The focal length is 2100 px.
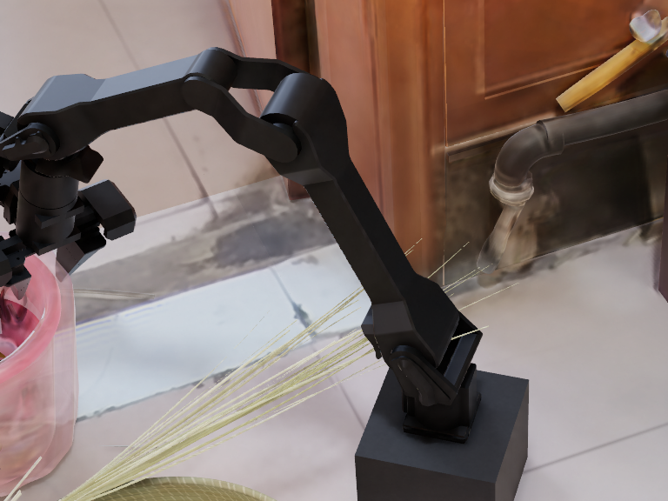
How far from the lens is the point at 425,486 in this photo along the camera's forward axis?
6.665 feet

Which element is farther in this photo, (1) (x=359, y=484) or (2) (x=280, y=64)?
(1) (x=359, y=484)

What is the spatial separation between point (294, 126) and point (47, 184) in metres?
0.301

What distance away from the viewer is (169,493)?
2.048 metres

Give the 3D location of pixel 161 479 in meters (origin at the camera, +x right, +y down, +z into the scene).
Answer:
(-0.167, 0.222, 2.031)

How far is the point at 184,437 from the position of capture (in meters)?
1.999

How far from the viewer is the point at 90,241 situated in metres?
2.122

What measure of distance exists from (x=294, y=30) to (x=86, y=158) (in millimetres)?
403

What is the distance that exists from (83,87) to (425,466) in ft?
1.594

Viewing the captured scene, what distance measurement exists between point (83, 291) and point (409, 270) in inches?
21.93

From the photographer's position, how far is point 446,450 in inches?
79.95

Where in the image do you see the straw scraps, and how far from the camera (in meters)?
(77, 290), 2.388 meters

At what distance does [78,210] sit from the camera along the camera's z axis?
2.051 meters

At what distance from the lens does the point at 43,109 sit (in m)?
1.934

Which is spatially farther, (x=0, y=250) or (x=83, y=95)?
(x=0, y=250)

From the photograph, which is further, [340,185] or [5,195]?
[5,195]

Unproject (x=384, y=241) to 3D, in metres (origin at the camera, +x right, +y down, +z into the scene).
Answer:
(0.047, -0.008, 1.929)

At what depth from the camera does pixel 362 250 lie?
1.917 metres
